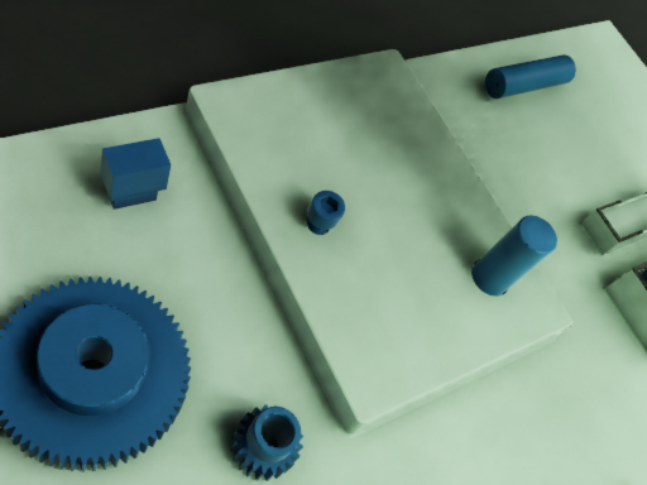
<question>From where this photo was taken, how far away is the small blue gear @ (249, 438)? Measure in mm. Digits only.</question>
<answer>229</answer>
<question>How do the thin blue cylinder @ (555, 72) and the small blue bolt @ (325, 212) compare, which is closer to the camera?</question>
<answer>small blue bolt</answer>
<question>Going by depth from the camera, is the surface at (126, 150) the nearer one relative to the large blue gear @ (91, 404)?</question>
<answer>nope</answer>
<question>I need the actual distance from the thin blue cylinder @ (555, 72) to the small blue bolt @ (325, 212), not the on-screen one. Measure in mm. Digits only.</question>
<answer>174</answer>
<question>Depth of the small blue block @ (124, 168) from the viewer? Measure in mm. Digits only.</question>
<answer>250</answer>
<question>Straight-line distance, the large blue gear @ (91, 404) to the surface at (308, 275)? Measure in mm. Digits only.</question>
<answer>89</answer>
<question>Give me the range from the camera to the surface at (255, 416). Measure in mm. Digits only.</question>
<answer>237</answer>
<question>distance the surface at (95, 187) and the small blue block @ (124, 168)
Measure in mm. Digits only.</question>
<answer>28</answer>
